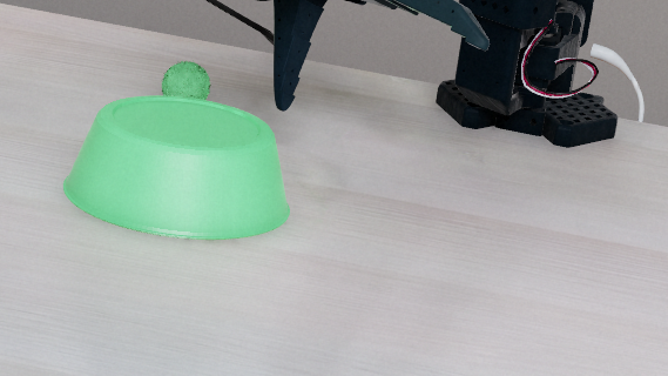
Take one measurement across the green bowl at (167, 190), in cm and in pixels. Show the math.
Physical size ≈ 10.2 cm
Edges: (77, 156), (282, 178)
Size in pixels = sqrt((282 - 77)^2 + (178 - 156)^2) = 206 px
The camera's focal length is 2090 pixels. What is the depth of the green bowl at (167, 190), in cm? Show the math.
Depth = focal length * physical size / size in pixels = 2090 * 10.2 / 206 = 103.5 cm
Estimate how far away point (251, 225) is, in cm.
101.7
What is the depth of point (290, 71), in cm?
111.2
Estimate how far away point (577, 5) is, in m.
1.297
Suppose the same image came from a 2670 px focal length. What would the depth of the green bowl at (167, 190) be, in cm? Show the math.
Depth = focal length * physical size / size in pixels = 2670 * 10.2 / 206 = 132.2 cm
